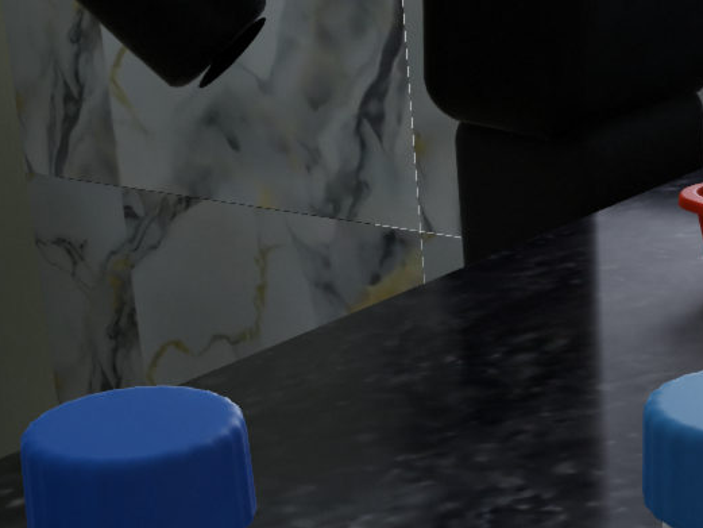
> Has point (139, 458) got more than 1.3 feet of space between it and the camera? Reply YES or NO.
NO.
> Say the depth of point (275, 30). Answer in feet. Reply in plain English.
About 8.4 feet.
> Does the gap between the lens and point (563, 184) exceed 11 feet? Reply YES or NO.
NO.
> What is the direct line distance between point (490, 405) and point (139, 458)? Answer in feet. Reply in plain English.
Approximately 2.3 feet.
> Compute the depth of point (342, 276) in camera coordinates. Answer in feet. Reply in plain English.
Point (342, 276) sits about 8.5 feet away.
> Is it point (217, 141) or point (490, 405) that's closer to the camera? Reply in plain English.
point (490, 405)
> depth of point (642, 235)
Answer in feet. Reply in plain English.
Looks like 4.0 feet.
